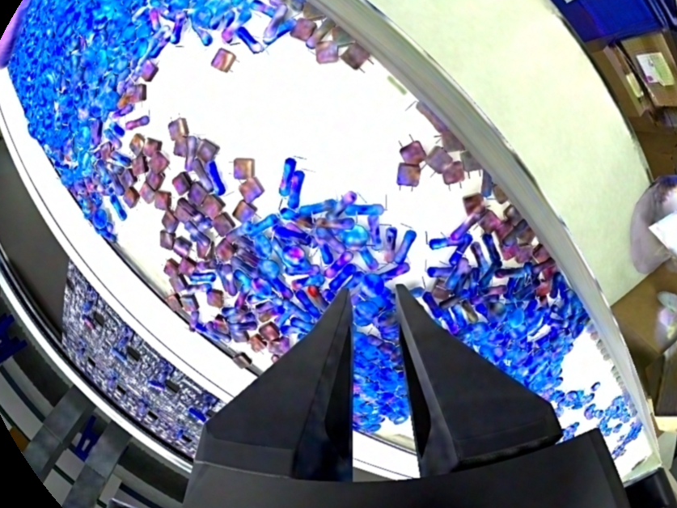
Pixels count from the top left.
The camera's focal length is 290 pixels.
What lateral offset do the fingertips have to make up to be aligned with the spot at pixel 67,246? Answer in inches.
Left: 9.0 in.
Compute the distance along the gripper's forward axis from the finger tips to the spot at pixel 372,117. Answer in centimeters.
4.7 cm.
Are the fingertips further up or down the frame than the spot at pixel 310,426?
Up.
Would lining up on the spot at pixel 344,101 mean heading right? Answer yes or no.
No.
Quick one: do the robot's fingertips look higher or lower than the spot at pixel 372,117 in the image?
Lower.
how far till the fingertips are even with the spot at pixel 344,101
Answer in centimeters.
4.9 cm.
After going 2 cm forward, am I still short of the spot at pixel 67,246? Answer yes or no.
Yes.
